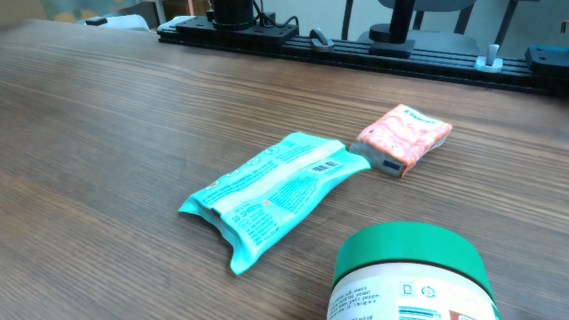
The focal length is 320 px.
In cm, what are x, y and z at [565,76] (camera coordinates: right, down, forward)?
(30.7, -8.9, 38.2)

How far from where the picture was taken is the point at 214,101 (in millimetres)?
382

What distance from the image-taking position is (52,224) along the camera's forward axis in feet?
0.714

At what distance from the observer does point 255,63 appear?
48.5 centimetres

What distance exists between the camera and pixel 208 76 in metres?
0.447

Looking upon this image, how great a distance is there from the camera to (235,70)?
46.2cm

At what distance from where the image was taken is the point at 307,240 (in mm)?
209

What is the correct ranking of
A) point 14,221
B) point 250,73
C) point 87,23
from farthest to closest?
point 87,23
point 250,73
point 14,221

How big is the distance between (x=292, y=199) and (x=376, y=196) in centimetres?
7.3

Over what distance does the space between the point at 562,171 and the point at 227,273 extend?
0.913 feet

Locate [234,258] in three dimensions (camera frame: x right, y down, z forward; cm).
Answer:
(-3.0, 5.9, 18.2)

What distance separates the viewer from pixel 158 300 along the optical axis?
6.74 inches

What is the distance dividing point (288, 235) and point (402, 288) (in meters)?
0.110

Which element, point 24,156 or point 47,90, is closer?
point 24,156

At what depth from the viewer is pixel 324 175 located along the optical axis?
22.6cm

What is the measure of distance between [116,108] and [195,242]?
241 mm

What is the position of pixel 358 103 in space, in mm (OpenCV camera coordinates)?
(81, -62, 374)

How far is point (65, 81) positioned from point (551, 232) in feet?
1.817

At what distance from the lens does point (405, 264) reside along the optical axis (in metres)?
0.118

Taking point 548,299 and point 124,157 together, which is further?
point 124,157

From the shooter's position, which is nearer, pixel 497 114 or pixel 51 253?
pixel 51 253

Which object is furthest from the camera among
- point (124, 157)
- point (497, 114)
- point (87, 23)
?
point (87, 23)

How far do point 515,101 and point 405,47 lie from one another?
0.470 ft
